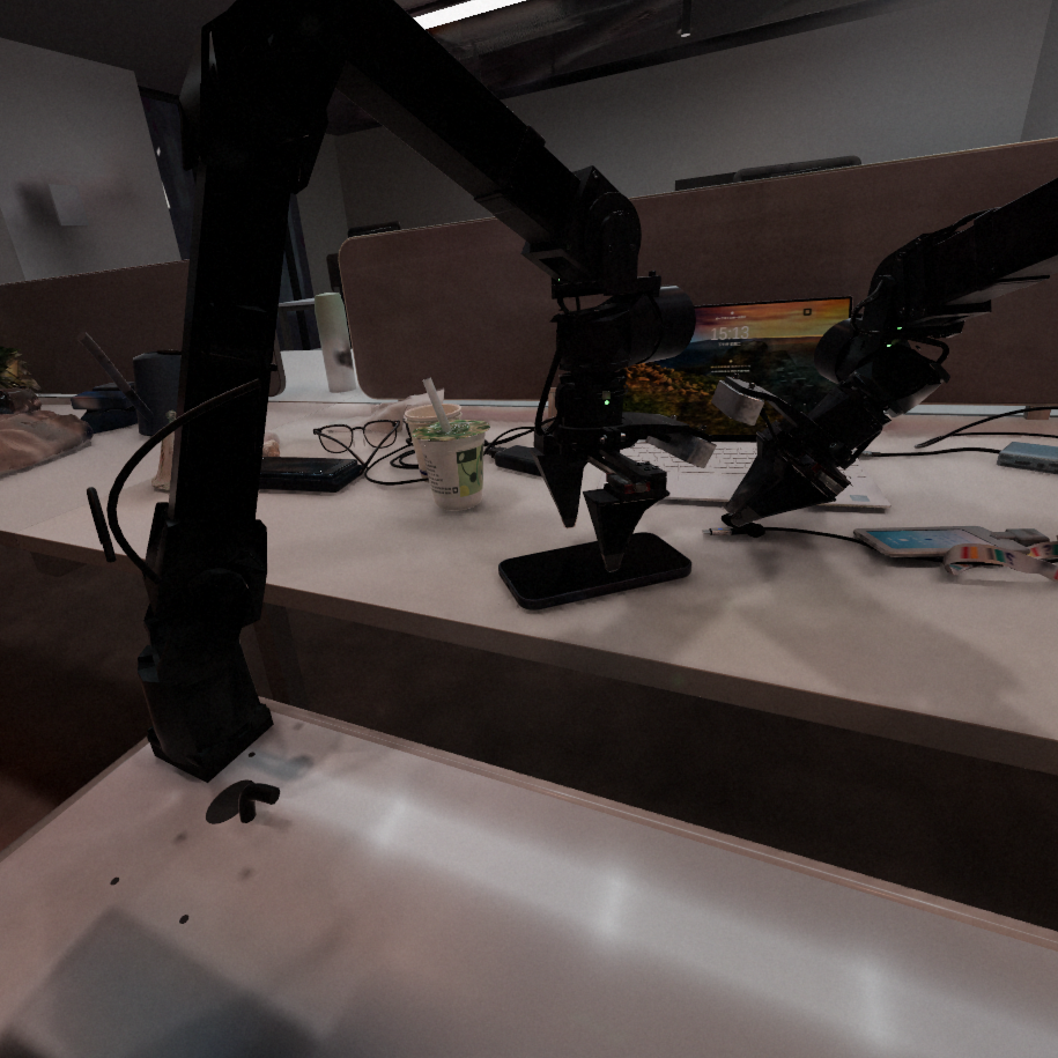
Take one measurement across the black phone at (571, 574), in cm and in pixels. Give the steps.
True size ~ 16.8 cm
Edge pixels: (507, 587), (680, 552)
Apparent size = sqrt((680 - 507)**2 + (587 - 552)**2) = 177 px
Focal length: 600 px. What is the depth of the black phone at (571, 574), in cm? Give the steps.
Distance = focal length * true size / apparent size = 600 * 16.8 / 177 = 56.9 cm
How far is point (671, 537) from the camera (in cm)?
60.9
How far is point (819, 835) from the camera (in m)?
1.081
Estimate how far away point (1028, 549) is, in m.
0.498
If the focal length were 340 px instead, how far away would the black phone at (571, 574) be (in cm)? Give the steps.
Distance = focal length * true size / apparent size = 340 * 16.8 / 177 = 32.3 cm
